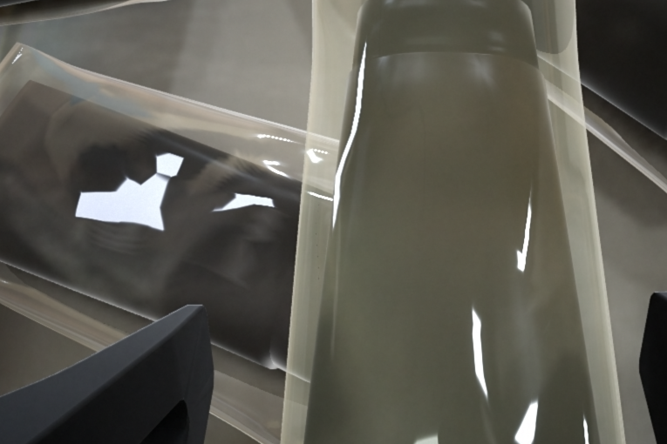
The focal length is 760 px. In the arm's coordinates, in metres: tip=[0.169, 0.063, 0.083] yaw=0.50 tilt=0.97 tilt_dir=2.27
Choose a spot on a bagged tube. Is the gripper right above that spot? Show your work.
Bagged tube: at (465, 179)
Where the gripper would land: (435, 349)
Error right in the image ≈ 0.008 m
Error up in the image ≈ 0.027 m
Image right, in the arm's axes = (cos(yaw), sin(yaw)) = (cos(0.50), sin(0.50)) = (0.878, 0.479)
Image up, in the arm's axes = (-sin(yaw), cos(yaw)) = (-0.479, 0.878)
Move = error right · image right + error up · image up = 0.008 · (0.878, 0.479) + 0.027 · (-0.479, 0.878) = (-0.006, 0.028) m
Target = tip + move = (0.169, 0.063) + (-0.006, 0.028) = (0.163, 0.091) m
Distance to move = √((-0.006)² + 0.028²) = 0.029 m
Lined up (within 0.02 m)? 0.029 ≥ 0.02, so no
